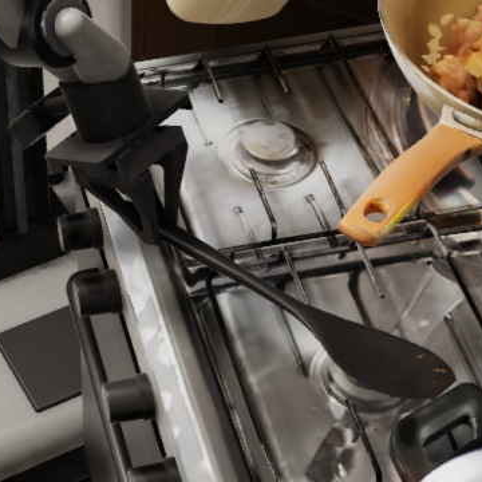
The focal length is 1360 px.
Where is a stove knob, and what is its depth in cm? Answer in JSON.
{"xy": [118, 398], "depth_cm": 112.7}
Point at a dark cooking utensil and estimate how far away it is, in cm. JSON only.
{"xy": [362, 356], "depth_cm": 96.0}
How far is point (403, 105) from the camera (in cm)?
126.2
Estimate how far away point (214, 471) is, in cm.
99.4
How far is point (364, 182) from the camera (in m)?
1.20
